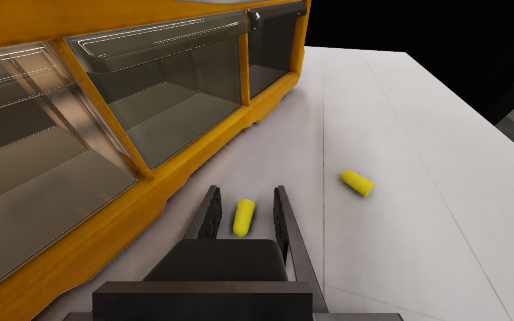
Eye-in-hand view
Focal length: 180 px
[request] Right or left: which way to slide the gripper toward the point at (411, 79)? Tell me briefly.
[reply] Easy: right.
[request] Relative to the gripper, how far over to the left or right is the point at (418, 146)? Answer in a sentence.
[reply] I'd say 177 mm right.
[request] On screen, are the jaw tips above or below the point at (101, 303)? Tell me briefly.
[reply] The jaw tips appear above the point at (101, 303) in the picture.
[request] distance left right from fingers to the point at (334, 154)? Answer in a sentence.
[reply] That's 85 mm right.
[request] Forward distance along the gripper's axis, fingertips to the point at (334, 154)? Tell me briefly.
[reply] 61 mm.
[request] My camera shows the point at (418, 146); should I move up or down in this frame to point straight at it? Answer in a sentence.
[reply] Nudge it up.
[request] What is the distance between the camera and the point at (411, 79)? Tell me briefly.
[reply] Looks like 311 mm.
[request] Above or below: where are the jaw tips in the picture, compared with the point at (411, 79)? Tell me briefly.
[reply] The jaw tips appear below the point at (411, 79) in the picture.
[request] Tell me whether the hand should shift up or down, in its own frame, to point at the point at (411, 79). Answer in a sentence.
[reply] Shift up.
